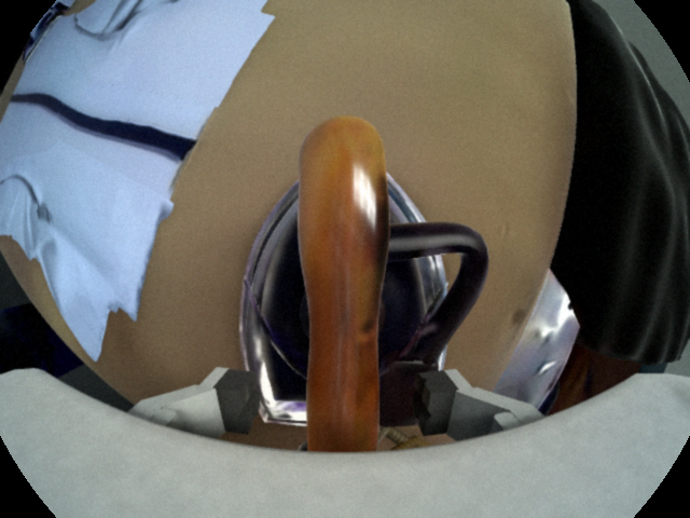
Q1. Say how far the silver steam iron located at x=357, y=258 is from point x=585, y=269.
A) 20 cm
B) 34 cm
C) 59 cm
A1. B)

Q2. please estimate depth for the silver steam iron located at x=357, y=258
A) 17 cm
B) 8 cm
A2. B)

Q3. Checking: how far is point x=307, y=136 from my camera right now?
A) 9 cm
B) 5 cm
C) 1 cm
D) 3 cm
A3. A)

Q4. Would point x=585, y=269 be more than 10 cm from the camera in this shot?
A) Yes
B) No
A4. A)

Q5. Estimate depth: point x=401, y=285.
A) 13 cm
B) 4 cm
C) 8 cm
A5. A)

